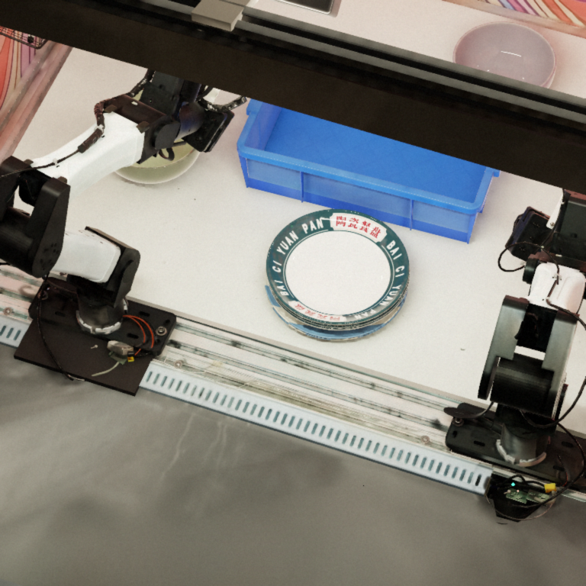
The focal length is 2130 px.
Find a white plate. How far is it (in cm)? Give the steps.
Position in the image: (349, 249)
Opposite edges: (265, 267), (409, 267)
Span in pixels = 409 - 265 = 144 px
Actual span ≈ 20.0 cm
Distance = focal length · actual span / span in pixels = 2130 · 20.0 / 144 = 295.8 cm
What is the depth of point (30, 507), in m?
2.79
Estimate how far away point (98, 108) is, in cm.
273.2
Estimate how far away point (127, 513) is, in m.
2.79
